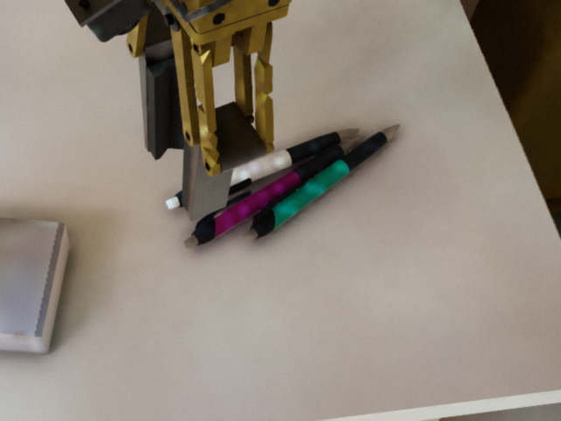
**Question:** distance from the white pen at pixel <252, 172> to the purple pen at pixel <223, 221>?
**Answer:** ~4.0 centimetres.

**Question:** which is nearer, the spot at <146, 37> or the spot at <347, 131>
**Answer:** The spot at <146, 37>.

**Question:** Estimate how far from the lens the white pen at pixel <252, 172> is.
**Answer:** ~47.1 centimetres.

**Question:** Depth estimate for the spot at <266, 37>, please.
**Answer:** ~30.2 centimetres.

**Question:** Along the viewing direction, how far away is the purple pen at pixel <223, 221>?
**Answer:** ~44.9 centimetres.

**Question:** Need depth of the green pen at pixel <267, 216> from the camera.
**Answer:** ~45.4 centimetres.

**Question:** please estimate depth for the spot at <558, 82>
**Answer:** ~79.5 centimetres.

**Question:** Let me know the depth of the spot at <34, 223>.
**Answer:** ~41.6 centimetres.

